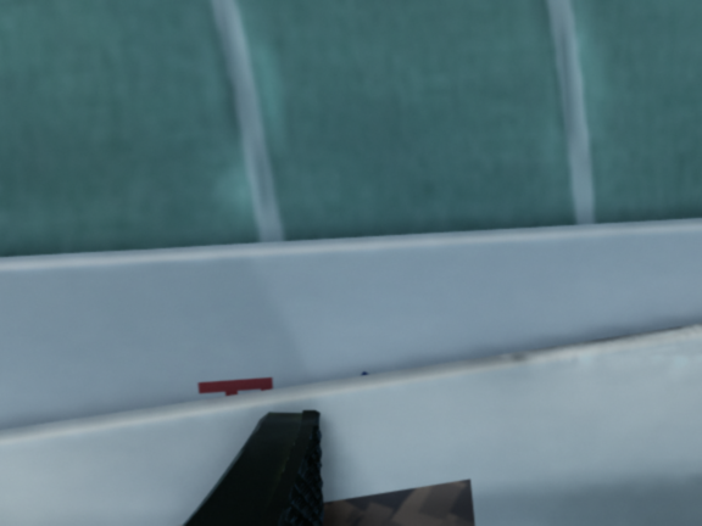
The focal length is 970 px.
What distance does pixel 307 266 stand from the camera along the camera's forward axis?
112 mm

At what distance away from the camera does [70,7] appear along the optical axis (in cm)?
10.2

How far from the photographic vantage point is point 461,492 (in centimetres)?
12.2

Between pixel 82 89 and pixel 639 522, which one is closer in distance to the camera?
pixel 82 89

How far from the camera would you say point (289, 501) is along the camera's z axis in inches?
3.54

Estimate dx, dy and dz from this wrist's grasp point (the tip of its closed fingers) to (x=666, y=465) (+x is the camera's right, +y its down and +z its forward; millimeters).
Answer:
(-5, 1, 8)

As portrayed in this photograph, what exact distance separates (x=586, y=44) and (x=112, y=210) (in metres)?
0.06

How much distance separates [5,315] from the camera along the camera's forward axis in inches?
4.37

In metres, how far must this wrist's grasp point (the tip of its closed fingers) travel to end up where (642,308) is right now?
0.02

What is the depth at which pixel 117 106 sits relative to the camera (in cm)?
10.6

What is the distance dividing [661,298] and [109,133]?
0.07m

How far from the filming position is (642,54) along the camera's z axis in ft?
0.36

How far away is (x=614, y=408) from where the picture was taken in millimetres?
120

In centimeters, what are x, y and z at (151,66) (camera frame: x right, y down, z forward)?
(-2.1, -2.1, 10.5)

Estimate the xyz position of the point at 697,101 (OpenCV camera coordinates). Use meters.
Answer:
(0.041, -0.019, 0.113)

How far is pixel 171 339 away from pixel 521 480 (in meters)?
0.05

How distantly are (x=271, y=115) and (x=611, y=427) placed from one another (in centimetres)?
5.7

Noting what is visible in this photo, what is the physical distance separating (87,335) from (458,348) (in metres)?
0.04

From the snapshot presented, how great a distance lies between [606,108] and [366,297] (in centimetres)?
3.6

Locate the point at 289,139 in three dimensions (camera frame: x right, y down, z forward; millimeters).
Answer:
(-7, -14, 110)

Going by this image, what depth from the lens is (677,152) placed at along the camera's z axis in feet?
0.38
